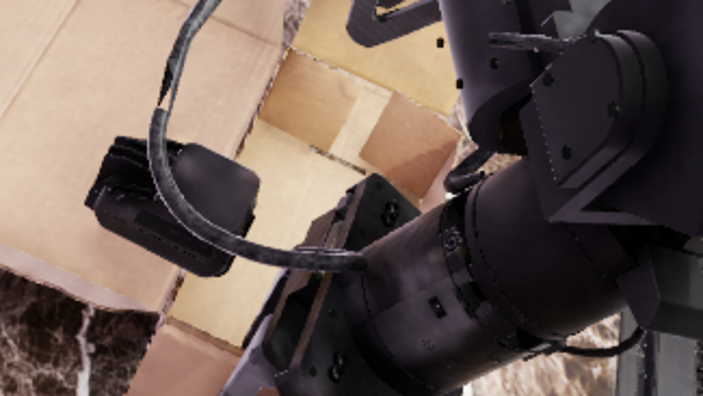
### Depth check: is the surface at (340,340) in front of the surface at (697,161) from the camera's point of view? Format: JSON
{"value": false}

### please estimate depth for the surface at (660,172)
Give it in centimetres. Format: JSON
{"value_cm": 38.4}

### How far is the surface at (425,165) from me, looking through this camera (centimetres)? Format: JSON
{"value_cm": 70.7}

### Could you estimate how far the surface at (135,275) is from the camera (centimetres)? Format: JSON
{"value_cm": 56.3}

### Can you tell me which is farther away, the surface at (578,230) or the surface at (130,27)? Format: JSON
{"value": "surface at (130,27)"}

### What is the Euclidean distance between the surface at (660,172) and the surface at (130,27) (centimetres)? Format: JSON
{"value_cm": 32.7}

